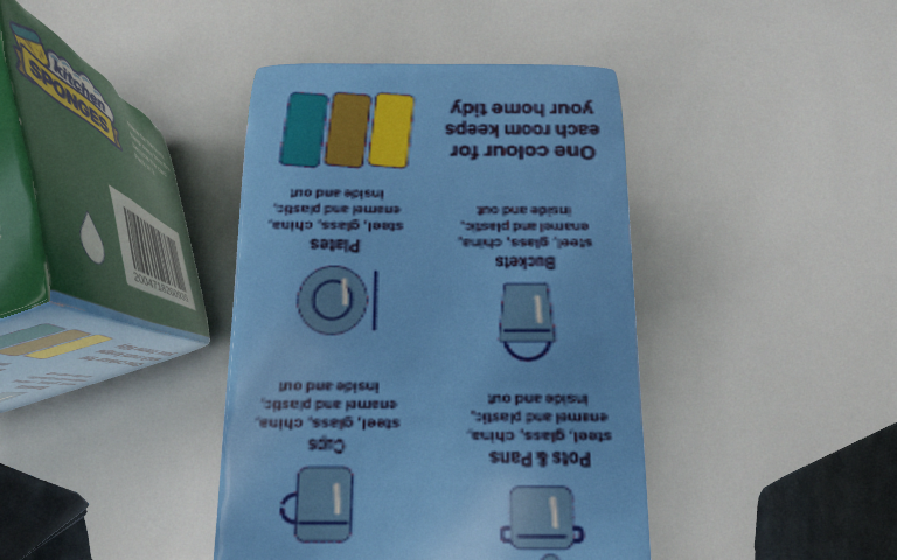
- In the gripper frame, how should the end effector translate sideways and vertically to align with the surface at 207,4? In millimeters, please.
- Left 75mm, up 93mm.
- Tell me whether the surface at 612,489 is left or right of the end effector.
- Right.
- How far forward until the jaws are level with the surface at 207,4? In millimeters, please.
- Approx. 131mm.
